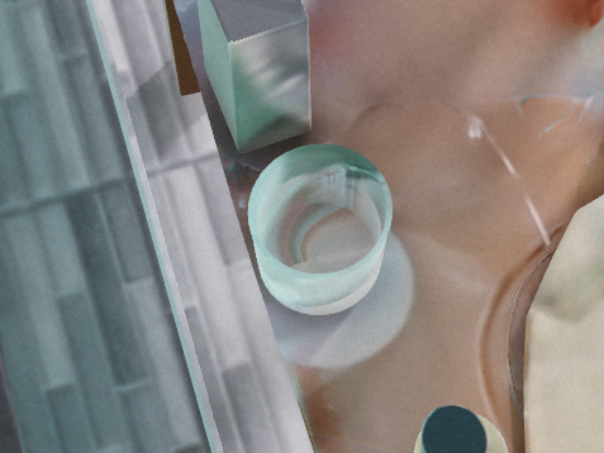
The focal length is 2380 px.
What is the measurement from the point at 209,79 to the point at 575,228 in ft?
0.498

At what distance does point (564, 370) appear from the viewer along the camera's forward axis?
0.865 metres

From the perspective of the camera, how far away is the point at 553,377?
86.5cm

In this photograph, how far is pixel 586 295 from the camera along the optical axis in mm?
870

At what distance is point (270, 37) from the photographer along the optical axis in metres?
0.823

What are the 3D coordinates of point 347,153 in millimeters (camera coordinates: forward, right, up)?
(846, 16, 26)

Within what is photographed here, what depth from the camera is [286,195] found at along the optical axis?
877mm

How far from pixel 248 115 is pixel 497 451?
0.176 m

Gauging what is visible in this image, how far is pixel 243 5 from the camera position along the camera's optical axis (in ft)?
2.703

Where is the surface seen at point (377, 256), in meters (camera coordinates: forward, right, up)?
(0.845, 0.027, -0.011)

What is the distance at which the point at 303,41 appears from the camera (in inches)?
32.85

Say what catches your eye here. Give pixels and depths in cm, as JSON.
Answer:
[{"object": "clear cup", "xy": [328, 223], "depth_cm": 89.2}, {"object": "grey carton", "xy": [256, 6], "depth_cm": 82.4}]

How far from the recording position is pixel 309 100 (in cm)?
88.2

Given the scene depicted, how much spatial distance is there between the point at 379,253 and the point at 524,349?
0.070 m

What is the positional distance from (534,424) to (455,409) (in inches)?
5.03
